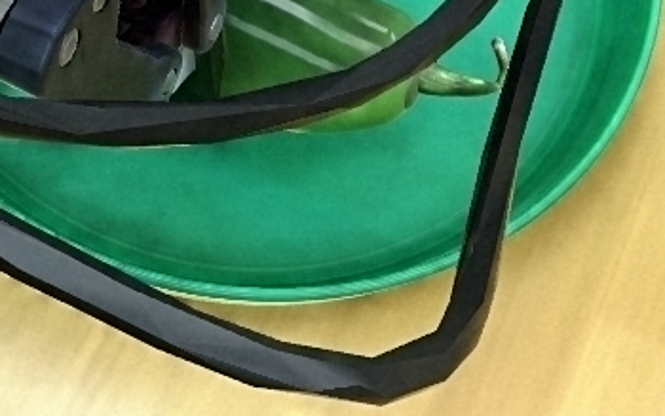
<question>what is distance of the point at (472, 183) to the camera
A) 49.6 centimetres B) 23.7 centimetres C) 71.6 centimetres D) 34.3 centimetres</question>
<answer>D</answer>
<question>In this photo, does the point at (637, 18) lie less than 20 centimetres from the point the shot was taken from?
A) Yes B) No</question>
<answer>B</answer>
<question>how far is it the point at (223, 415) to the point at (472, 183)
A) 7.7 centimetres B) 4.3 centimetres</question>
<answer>A</answer>
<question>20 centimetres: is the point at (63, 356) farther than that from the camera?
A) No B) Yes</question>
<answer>B</answer>
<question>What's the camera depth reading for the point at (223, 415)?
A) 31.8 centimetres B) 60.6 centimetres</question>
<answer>A</answer>
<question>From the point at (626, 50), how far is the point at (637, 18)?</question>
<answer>0.8 centimetres</answer>
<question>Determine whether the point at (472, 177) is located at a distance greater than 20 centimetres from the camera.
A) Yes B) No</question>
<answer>A</answer>
